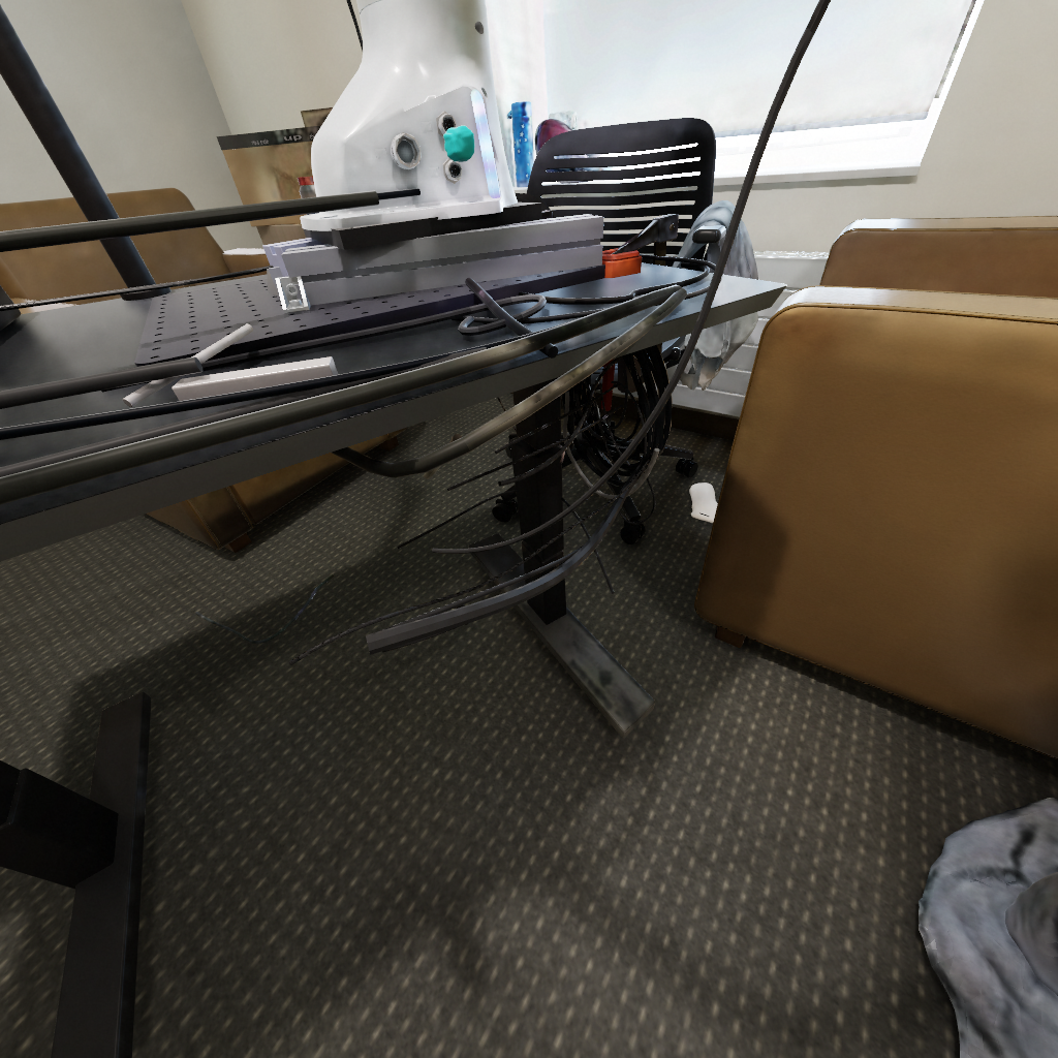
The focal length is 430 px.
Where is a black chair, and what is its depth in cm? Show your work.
Pixel: (664, 132)
Endpoints: (534, 160), (714, 175)
Size in pixels = √((714 − 534)² + (175 − 160)²) = 181 px
True size ≈ 45.0 cm
Distance from the camera = focal length × true size / size in pixels = 430 × 45.0 / 181 = 106.9 cm
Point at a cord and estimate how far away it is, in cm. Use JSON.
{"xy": [477, 309], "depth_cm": 36.4}
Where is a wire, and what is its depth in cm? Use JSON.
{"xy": [655, 413], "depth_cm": 13.8}
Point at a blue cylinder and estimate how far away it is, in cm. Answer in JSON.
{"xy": [527, 160], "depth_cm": 151.9}
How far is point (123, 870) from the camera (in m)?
0.63
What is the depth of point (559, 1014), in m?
0.55
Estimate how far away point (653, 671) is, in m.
0.91
